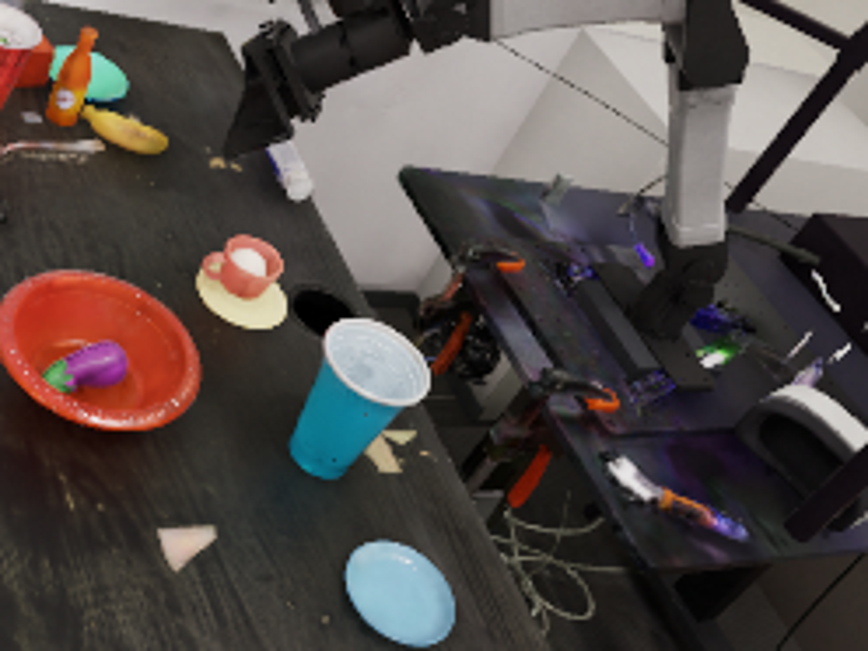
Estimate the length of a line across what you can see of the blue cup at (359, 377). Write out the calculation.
Real span ~ 13.7 cm
Edges: (290, 443), (403, 336)
Apparent span = sqrt((403 - 290)**2 + (443 - 336)**2) = 156 px
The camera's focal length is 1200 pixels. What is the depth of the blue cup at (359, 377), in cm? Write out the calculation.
Depth = focal length * real span / apparent span = 1200 * 13.7 / 156 = 105.4 cm
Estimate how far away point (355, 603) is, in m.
0.96
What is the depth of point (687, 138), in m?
1.21
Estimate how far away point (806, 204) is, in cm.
230.9
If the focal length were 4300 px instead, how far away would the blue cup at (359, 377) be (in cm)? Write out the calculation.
Depth = focal length * real span / apparent span = 4300 * 13.7 / 156 = 377.6 cm
